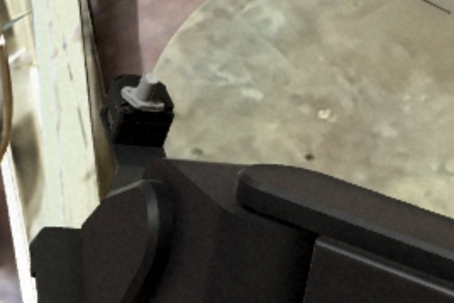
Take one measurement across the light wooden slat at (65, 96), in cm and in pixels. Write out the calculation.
Actual span ≈ 2.5 cm
Edge pixels: (40, 99), (89, 95)
Span in pixels = sqrt((89 - 40)^2 + (99 - 95)^2) = 49 px
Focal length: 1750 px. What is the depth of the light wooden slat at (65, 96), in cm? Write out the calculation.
Depth = focal length * actual span / span in pixels = 1750 * 2.5 / 49 = 89.3 cm
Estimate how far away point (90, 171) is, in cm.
87.0
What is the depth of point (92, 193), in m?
0.866
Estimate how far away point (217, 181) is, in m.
0.655
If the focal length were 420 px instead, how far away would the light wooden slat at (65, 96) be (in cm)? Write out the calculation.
Depth = focal length * actual span / span in pixels = 420 * 2.5 / 49 = 21.4 cm
